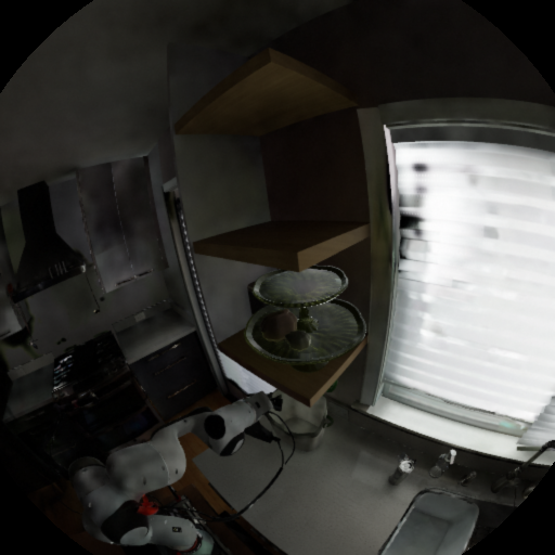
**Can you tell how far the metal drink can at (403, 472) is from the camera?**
Roughly 47.9 centimetres from the viewpoint.

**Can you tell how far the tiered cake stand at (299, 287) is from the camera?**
Roughly 50.5 centimetres from the viewpoint.

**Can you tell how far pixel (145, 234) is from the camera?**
Roughly 175.9 centimetres from the viewpoint.

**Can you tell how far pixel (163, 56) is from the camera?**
Roughly 45.2 centimetres from the viewpoint.

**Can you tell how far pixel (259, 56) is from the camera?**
Roughly 25.2 centimetres from the viewpoint.

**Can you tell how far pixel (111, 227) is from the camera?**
Roughly 151.0 centimetres from the viewpoint.

